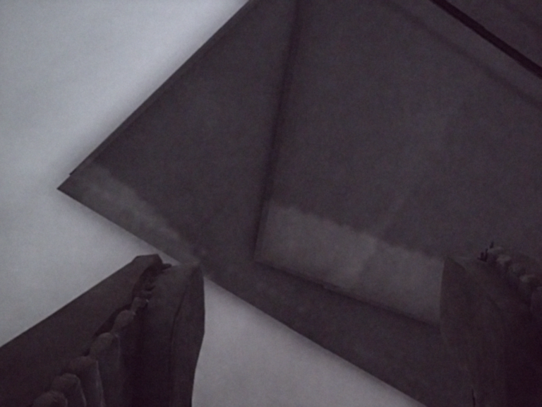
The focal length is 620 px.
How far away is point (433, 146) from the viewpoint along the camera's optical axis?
14.5cm

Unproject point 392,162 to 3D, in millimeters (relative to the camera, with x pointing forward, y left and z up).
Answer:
(144, -28, 9)

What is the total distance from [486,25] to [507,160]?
0.03 m

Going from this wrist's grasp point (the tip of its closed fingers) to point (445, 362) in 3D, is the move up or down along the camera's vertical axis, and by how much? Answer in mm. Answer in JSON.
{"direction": "down", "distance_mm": 26}

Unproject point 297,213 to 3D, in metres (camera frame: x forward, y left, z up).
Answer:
(0.142, -0.006, -0.002)

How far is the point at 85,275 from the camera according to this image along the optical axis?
15.1 centimetres

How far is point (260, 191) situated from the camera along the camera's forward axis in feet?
0.48

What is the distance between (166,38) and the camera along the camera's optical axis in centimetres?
14.9

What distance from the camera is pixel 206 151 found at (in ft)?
0.47

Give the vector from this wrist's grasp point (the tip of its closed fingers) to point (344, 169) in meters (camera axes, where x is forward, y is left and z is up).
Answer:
(0.054, -0.009, 0.021)

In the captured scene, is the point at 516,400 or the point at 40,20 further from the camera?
the point at 40,20

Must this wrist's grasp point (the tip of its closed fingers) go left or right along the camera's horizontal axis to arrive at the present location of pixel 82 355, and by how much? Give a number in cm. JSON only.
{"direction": "left", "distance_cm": 2.4}

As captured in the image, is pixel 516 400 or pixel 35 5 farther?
pixel 35 5

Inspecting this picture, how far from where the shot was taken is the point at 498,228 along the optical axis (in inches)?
5.82

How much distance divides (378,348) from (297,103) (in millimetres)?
62

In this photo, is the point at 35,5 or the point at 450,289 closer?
the point at 450,289

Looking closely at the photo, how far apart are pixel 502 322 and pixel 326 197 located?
3.05 inches

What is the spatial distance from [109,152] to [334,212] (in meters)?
0.05

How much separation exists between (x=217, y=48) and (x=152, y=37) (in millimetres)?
18

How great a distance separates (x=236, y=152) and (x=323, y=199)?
0.02m

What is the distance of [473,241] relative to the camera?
14.7 centimetres

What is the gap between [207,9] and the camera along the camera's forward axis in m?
0.15

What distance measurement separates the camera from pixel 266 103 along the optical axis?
144 mm

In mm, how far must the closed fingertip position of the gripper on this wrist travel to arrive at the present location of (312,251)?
55

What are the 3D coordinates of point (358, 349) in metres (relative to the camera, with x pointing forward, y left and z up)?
(0.152, -0.021, -0.035)
